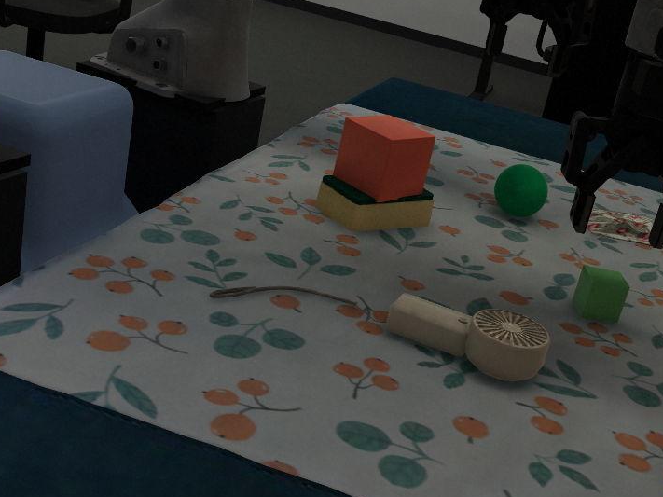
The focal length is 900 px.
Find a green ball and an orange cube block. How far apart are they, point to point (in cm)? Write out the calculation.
Green ball: pixel (510, 193), depth ≈ 103.6 cm
Orange cube block: pixel (371, 154), depth ≈ 90.6 cm
Gap across the image ≈ 15.9 cm
Depth gap = 103.6 - 90.6 = 13.0 cm
Distance = √(gap across the image² + depth gap²) = √(15.9² + 13.0²) = 20.5 cm
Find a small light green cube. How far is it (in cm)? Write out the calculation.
Pixel: (604, 296)
Edge pixels: (576, 287), (624, 302)
Size in the image = √((624 - 576)² + (302 - 287)²) = 50 px
True size ≈ 4.9 cm
Depth = focal length × true size / size in the image = 900 × 4.9 / 50 = 88.2 cm
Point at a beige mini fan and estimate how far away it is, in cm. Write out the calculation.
Pixel: (522, 353)
Edge pixels: (390, 306), (545, 358)
Size in the image = √((545 - 390)² + (358 - 306)²) = 163 px
True size ≈ 12.8 cm
Depth = focal length × true size / size in the image = 900 × 12.8 / 163 = 70.7 cm
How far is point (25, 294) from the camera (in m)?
0.657
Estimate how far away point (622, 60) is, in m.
2.155
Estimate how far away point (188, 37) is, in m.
1.183
